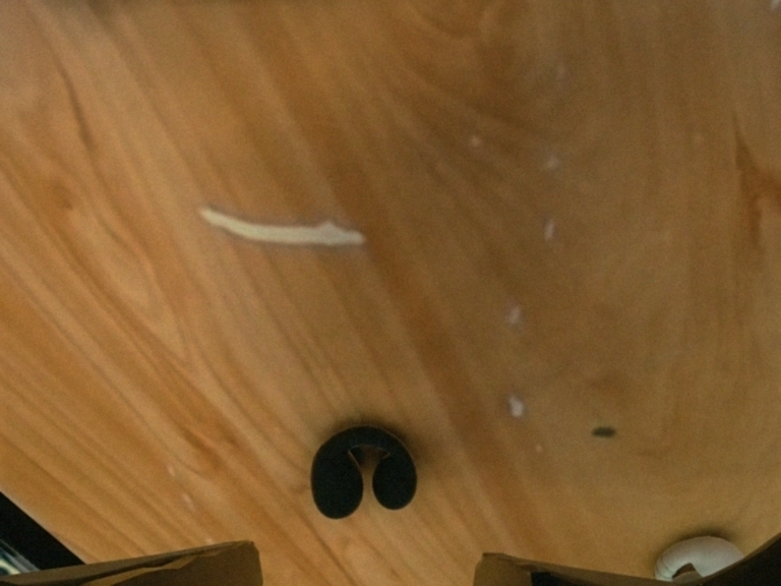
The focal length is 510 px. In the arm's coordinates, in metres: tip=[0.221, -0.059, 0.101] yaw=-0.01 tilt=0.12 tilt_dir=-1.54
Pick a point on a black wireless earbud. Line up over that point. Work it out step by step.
Black wireless earbud: at (332, 488)
Going straight down, the gripper lands at: (368, 444)
Offset right in the picture ≈ -0.009 m
Offset up in the picture ≈ -0.006 m
Picture right, in the arm's axes = (cos(yaw), sin(yaw)) = (cos(-0.01), sin(-0.01)) = (1.000, -0.010)
Picture up, in the arm's axes = (-sin(yaw), cos(yaw)) = (0.010, 1.000)
Move = offset right · picture right + offset up · picture up = -0.009 · (1.000, -0.010) + (-0.006) · (0.010, 1.000) = (-0.009, -0.006) m
New position = tip + move = (0.221, -0.059) + (-0.009, -0.006) = (0.212, -0.065) m
Length of the move = √((-0.009)² + (-0.006)²) = 0.011 m
Already lined up (within 0.02 m)? 0.011 < 0.02, so yes
